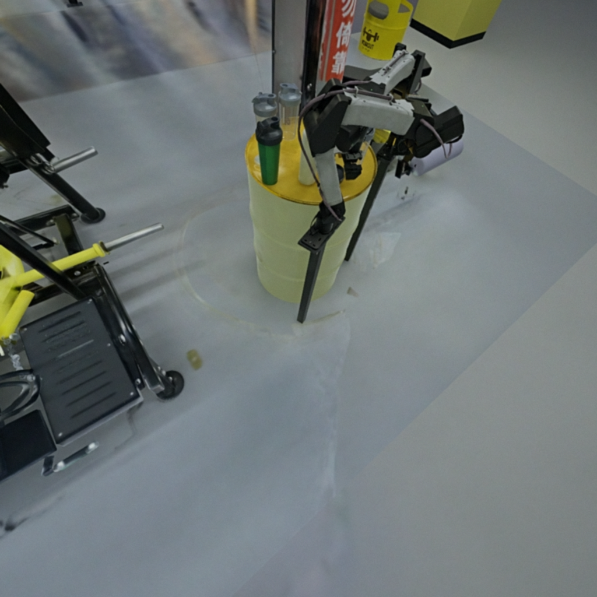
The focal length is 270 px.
How far off is the green shaker seen at <265, 154> from whoever took this picture? I need it in cm.
Approximately 94.9 cm.

Which is closer: the clear shaker seen at <291, 119>, the dark grey shaker lid seen at <272, 127>?
The dark grey shaker lid.

Camera distance of point <461, 123>? I need it in cm.
Approximately 66.8 cm.

What's the depth of point <407, 140> in this frame? I need it in cm.
Approximately 75.1 cm.

